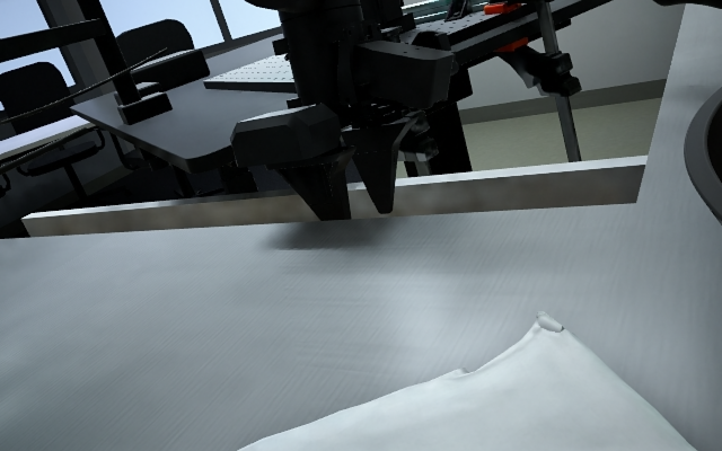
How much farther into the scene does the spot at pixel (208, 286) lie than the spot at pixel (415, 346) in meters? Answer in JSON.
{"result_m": 0.111}

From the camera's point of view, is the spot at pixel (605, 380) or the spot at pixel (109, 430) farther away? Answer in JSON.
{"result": "spot at pixel (109, 430)"}

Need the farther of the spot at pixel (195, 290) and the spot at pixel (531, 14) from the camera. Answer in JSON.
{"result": "spot at pixel (531, 14)"}

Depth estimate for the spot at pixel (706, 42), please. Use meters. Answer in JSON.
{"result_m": 0.522}

